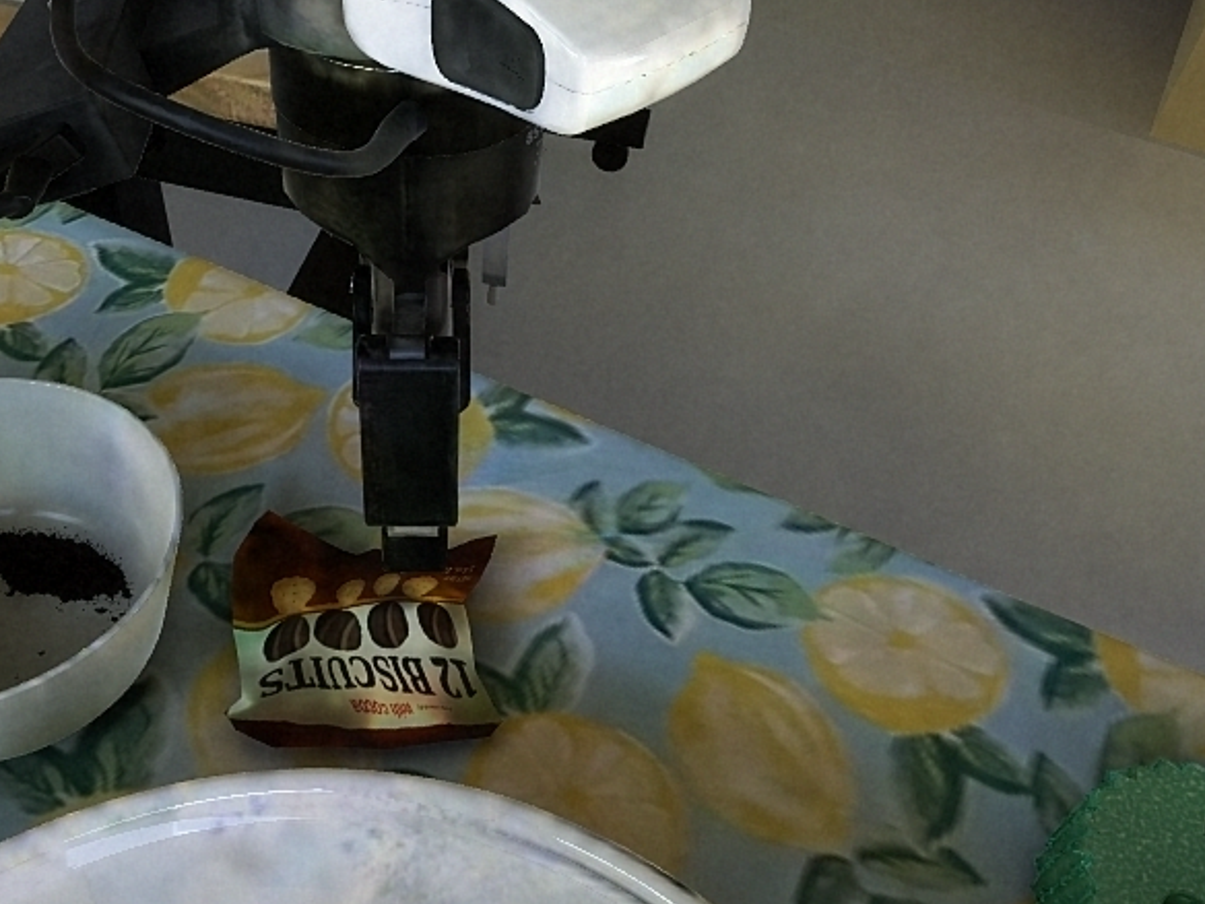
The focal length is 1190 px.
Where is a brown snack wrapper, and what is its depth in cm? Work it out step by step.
Pixel: (393, 657)
Endpoints: (233, 626), (469, 637)
Size in the image = √((469 - 233)² + (637 - 626)²) = 236 px
Physical size ≈ 8.7 cm
Distance from the camera = focal length · physical size / size in the image = 1190 · 8.7 / 236 = 43.9 cm
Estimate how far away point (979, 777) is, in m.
0.433
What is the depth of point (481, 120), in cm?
30.0
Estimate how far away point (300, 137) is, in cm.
31.3
